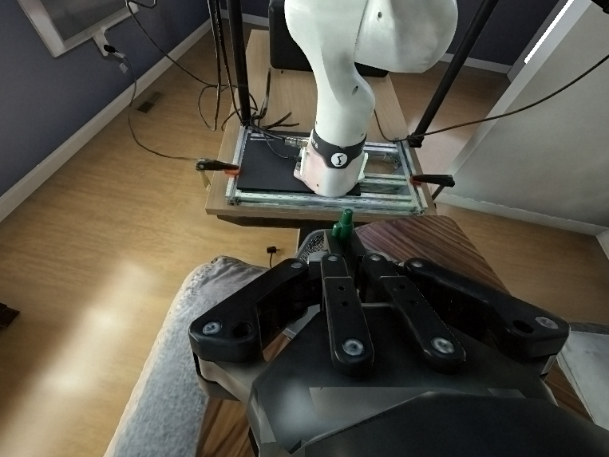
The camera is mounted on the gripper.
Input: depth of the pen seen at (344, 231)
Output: About 15.2 centimeters.
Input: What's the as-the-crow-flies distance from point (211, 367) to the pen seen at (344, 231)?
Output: Just about 9.7 centimeters.
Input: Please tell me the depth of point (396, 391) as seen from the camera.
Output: 6.6 centimeters or so.
